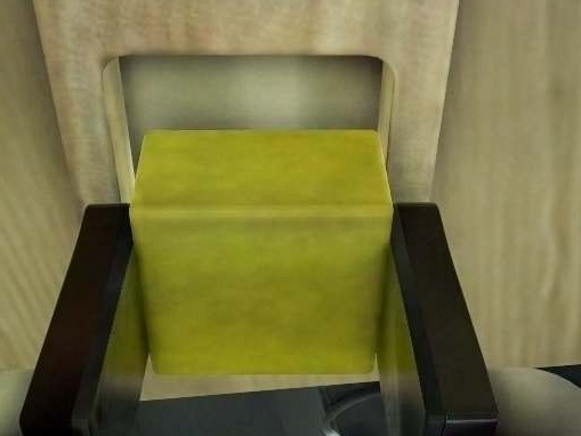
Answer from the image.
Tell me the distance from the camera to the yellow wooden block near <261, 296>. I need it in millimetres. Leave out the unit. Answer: 104
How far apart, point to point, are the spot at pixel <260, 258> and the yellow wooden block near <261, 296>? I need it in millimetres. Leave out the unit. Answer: 7
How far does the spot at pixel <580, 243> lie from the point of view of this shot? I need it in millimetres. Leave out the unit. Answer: 148
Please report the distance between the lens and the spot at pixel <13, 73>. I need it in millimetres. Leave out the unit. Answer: 124
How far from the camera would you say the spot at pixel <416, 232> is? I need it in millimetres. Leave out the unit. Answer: 100
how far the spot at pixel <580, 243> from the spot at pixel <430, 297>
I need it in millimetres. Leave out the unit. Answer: 67
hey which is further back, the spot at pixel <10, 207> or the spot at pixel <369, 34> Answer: spot at pixel <10, 207>
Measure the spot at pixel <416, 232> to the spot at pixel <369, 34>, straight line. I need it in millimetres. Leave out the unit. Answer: 26
